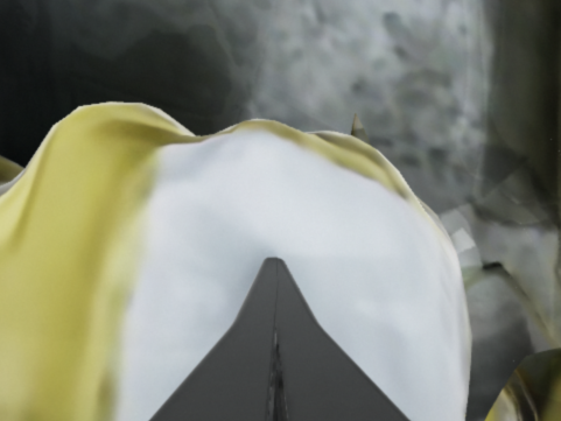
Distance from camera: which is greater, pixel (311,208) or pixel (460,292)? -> Pixel (460,292)
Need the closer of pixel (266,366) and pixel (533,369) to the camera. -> Pixel (266,366)
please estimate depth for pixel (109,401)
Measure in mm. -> 107 mm
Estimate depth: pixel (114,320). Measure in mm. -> 107 mm
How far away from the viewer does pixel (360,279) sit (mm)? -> 125 mm
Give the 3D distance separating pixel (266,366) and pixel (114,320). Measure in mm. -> 54 mm
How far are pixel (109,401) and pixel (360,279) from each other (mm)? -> 69 mm
